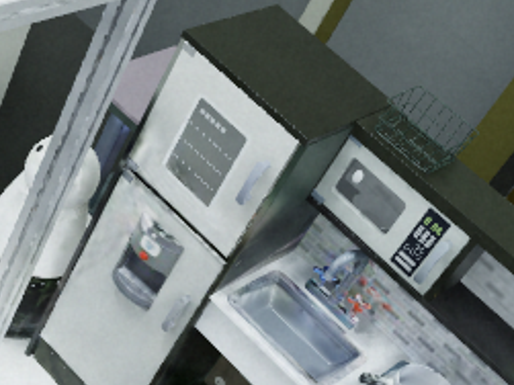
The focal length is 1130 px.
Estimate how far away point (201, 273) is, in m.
2.117
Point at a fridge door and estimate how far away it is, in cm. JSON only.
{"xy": [121, 347], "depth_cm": 233.6}
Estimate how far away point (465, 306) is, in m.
2.018
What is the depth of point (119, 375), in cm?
237.0
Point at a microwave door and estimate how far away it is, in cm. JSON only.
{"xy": [355, 168], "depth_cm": 200.4}
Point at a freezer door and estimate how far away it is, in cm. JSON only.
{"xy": [191, 119], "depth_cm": 201.1}
